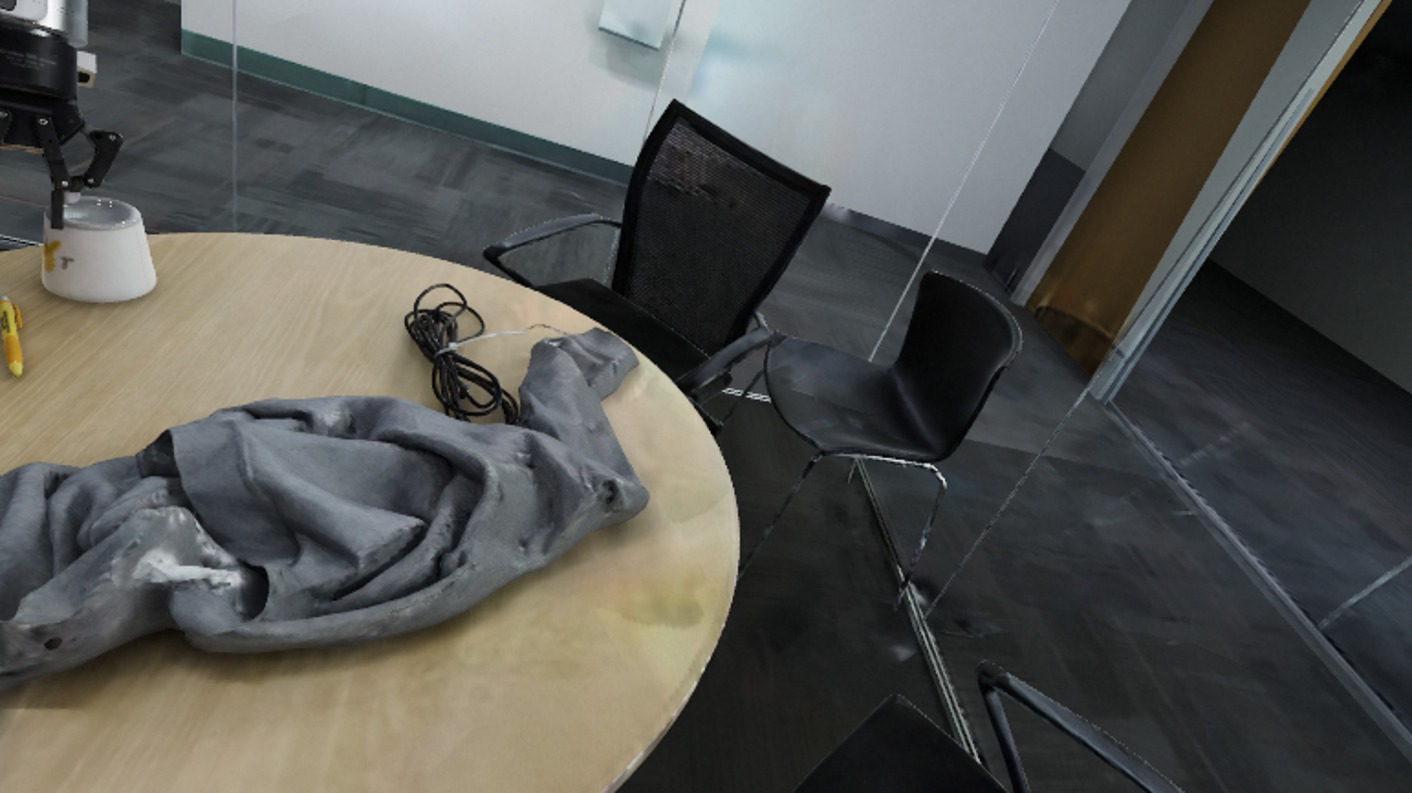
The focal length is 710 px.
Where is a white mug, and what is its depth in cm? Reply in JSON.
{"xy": [118, 244], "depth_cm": 78.0}
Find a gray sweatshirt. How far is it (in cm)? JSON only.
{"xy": [301, 477], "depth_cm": 59.9}
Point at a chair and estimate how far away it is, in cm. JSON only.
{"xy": [696, 233], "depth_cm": 167.3}
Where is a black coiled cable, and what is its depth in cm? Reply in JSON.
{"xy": [436, 350], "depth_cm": 89.1}
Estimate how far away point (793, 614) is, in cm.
178.3
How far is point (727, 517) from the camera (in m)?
0.874
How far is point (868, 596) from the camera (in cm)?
193.5
